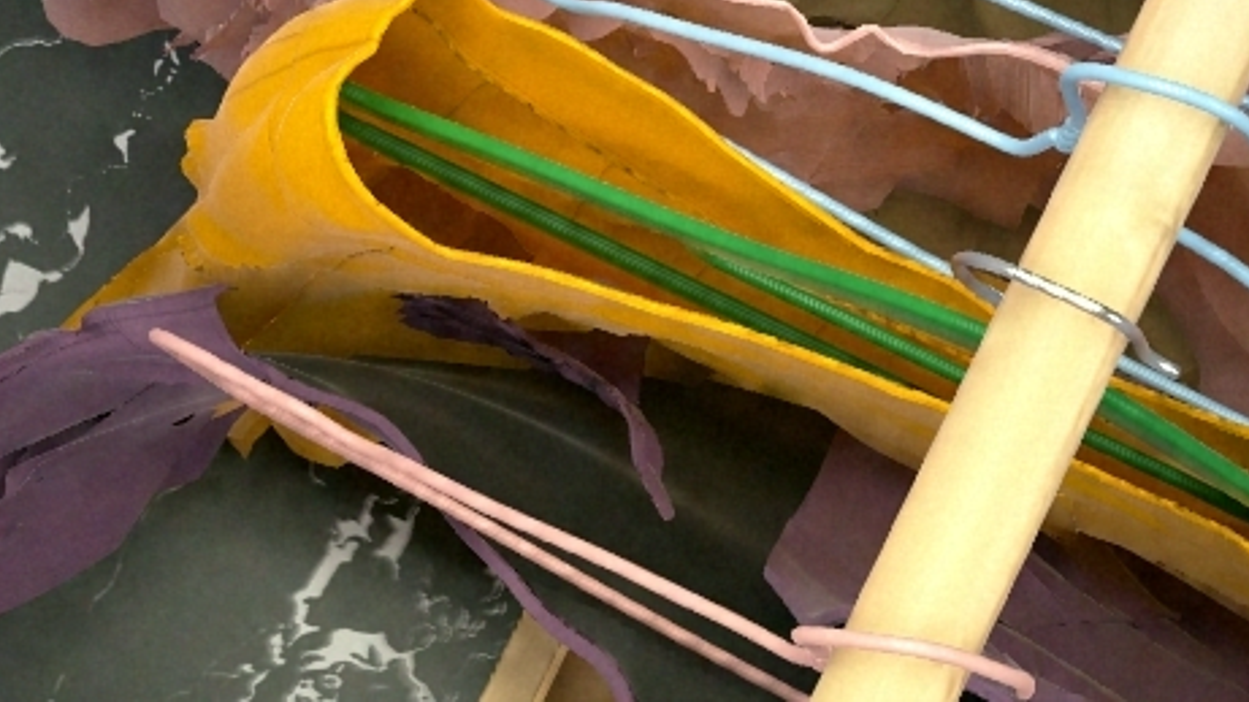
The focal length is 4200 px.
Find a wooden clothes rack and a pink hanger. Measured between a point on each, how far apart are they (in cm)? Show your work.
Wooden clothes rack: at (938, 589), depth ≈ 87.3 cm
Pink hanger: at (380, 464), depth ≈ 110.1 cm
Gap in the image plane ≈ 12.3 cm
Depth gap = 110.1 − 87.3 = 22.8 cm
Straight-line distance = √(gap in the image plane² + depth gap²) = √(12.3² + 22.8²) = 25.9 cm
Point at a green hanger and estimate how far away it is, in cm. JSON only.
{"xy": [746, 253], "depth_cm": 100.8}
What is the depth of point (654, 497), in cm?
111.1
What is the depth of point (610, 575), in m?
1.117
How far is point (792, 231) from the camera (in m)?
1.057
